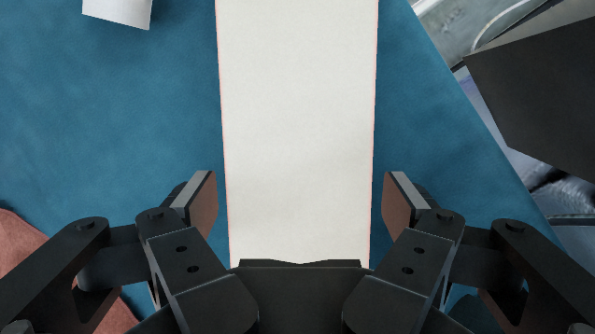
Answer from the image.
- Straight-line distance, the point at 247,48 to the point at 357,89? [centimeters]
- 4.1 cm
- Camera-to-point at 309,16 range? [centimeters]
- 11.5 cm
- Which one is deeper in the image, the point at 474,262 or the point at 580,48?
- the point at 580,48
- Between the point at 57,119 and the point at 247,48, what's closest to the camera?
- the point at 247,48
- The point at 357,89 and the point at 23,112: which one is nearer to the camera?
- the point at 357,89
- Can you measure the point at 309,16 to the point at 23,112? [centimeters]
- 22.1 cm
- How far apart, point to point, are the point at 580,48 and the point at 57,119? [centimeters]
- 34.0 cm
